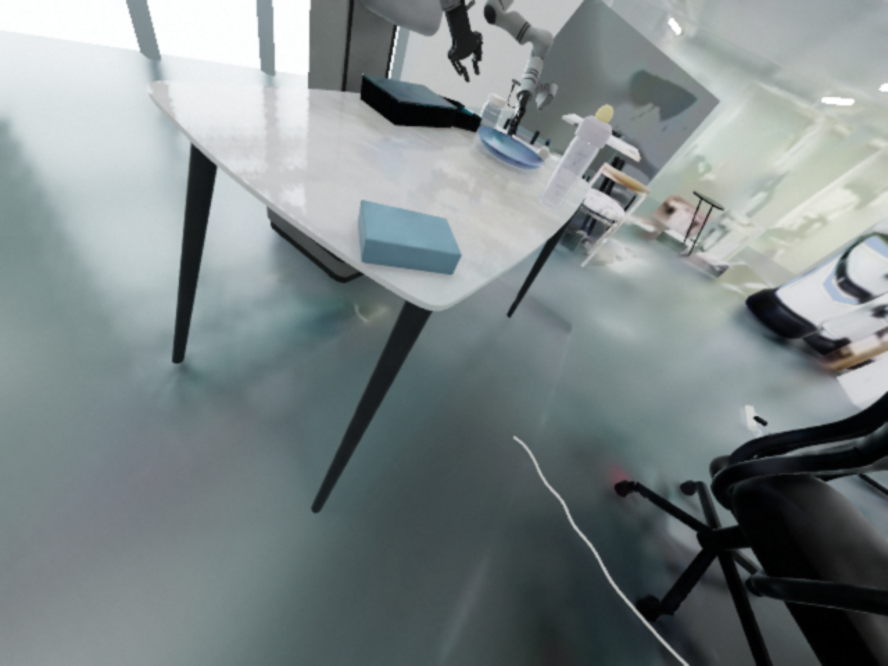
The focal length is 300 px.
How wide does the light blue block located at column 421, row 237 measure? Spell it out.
one hundred forty-one millimetres
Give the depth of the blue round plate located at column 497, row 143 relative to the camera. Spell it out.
one thousand forty-seven millimetres
